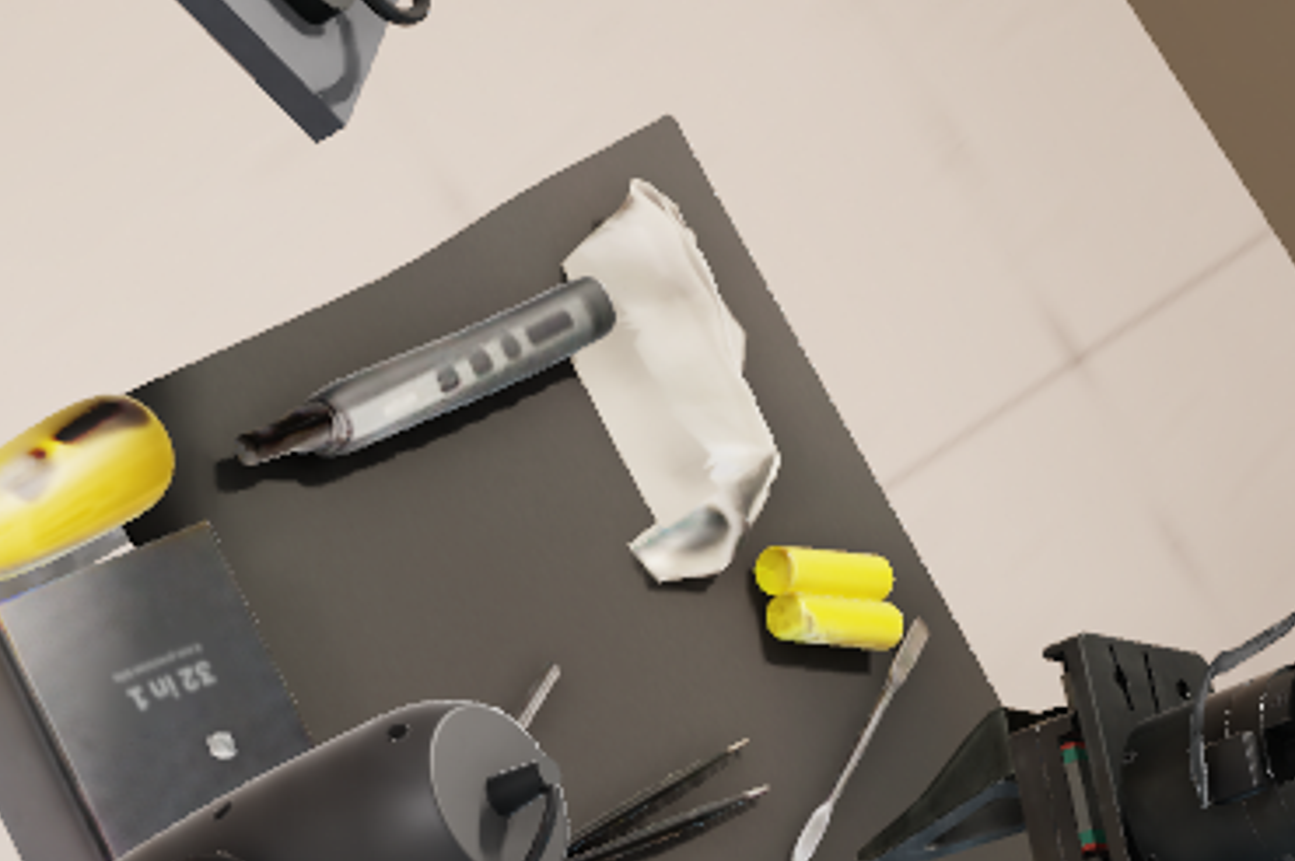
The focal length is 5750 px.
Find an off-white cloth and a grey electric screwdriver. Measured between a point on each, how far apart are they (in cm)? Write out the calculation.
Off-white cloth: pixel (677, 390), depth: about 167.8 cm
Grey electric screwdriver: pixel (390, 400), depth: about 155.6 cm
Gap in the image plane: about 7.9 cm
Depth gap = 167.8 - 155.6 = 12.2 cm
Straight-line distance = sqrt(gap in the image plane^2 + depth gap^2) = sqrt(7.9^2 + 12.2^2) = 14.5 cm
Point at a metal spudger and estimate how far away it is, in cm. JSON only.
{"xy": [838, 785], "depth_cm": 167.8}
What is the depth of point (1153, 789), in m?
1.504
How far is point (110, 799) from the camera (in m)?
1.402
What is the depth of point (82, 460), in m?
1.430
